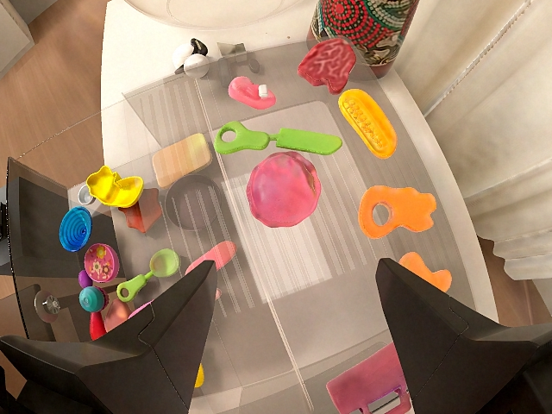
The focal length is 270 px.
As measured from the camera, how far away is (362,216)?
7.36 inches

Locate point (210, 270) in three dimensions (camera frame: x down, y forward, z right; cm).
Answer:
(2.3, 9.2, -2.3)

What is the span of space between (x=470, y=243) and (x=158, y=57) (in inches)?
22.44

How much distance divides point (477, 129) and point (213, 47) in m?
0.650

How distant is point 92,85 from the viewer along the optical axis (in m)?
1.088

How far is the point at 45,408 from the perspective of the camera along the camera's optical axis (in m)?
0.029

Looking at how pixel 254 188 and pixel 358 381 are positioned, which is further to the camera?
pixel 254 188

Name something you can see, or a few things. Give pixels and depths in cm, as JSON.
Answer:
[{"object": "yellow orange toy corn", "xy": [367, 123], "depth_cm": 20.8}, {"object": "red marbled toy", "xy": [339, 59], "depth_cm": 21.9}, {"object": "yellow mold", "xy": [100, 180], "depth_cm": 30.0}, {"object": "pink rounded toy", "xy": [244, 89], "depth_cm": 20.2}, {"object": "pink wavy-edged disc", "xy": [296, 189], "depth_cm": 18.1}]

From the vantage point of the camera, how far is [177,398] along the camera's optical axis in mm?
60

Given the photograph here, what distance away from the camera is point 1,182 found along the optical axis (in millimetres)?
941

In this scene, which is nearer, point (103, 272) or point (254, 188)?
point (254, 188)

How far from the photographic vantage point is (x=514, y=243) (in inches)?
26.24

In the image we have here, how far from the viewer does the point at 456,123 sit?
59.2 centimetres

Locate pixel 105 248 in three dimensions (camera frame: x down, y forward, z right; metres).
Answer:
(0.050, 0.276, -0.204)

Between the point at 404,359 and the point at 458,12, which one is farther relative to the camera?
the point at 458,12

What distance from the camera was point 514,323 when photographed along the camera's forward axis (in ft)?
2.994

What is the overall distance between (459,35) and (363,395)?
2.076ft

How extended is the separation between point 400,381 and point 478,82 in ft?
2.039
